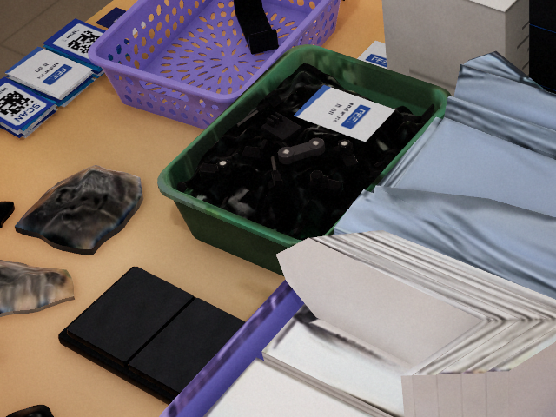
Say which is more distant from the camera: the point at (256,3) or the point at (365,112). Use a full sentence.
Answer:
Of the point at (256,3) and the point at (365,112), the one sitting further away is the point at (256,3).
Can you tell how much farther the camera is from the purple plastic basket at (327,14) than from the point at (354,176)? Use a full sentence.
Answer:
How much farther the purple plastic basket at (327,14) is than the point at (354,176) from the camera: 0.2m.
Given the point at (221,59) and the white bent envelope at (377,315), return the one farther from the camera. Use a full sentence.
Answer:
Comparing the point at (221,59) with the white bent envelope at (377,315), the object at greater depth is the point at (221,59).
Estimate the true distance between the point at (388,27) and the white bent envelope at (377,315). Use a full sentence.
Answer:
The segment joining the point at (388,27) and the white bent envelope at (377,315) has a length of 0.4m.
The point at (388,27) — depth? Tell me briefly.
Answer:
The point at (388,27) sits 1.4m from the camera.
